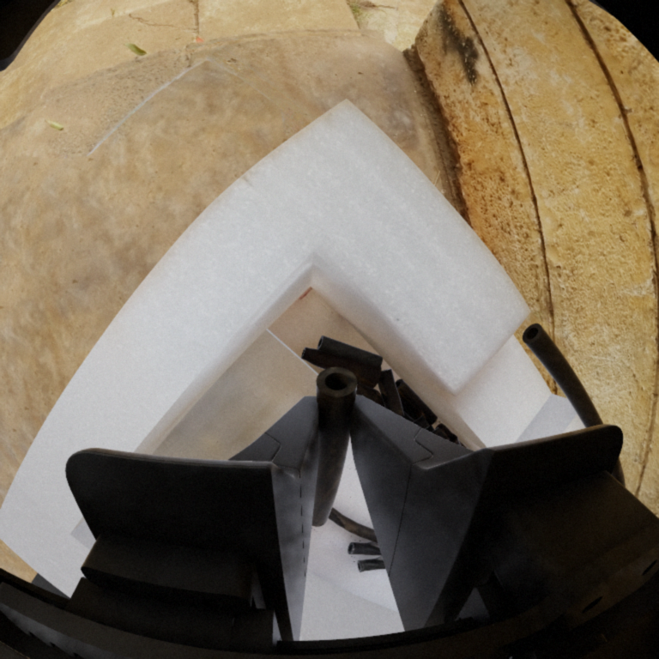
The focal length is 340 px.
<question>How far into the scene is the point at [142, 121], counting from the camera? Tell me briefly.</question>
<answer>54.7 cm or so.</answer>
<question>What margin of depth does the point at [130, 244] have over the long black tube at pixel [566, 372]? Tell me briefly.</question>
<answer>Roughly 42.6 cm.</answer>
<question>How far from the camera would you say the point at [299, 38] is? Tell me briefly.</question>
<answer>Looks like 59.9 cm.</answer>
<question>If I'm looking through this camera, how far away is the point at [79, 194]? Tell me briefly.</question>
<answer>53.2 cm from the camera.</answer>
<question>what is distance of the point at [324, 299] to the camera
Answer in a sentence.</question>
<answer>It's roughly 25.3 cm from the lens.</answer>
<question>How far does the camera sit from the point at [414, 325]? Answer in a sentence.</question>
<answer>The camera is 13.6 cm from the point at [414, 325].</answer>
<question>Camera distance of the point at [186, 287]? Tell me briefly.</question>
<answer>Close to 11.7 cm.</answer>
